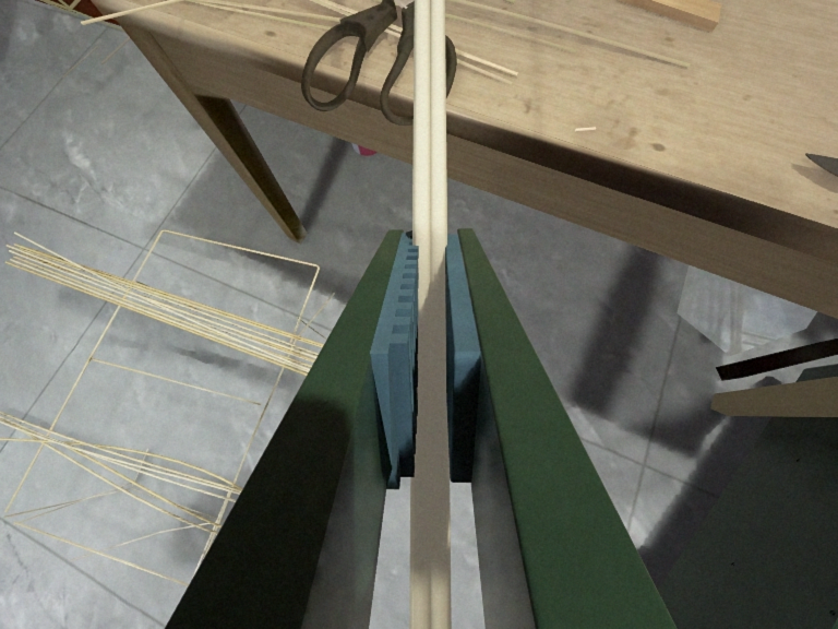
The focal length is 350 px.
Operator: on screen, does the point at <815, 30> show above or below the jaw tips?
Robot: Above.
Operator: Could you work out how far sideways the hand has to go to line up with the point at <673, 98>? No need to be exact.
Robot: Right 7 inches.
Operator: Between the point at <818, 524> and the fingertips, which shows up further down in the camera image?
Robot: The point at <818, 524>.
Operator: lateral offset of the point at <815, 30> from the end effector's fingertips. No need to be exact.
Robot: Right 11 inches.
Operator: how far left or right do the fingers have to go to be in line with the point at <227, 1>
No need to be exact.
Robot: Left 7 inches.
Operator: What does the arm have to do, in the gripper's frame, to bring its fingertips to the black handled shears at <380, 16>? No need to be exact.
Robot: Left 2 inches; up 4 inches; forward 10 inches.
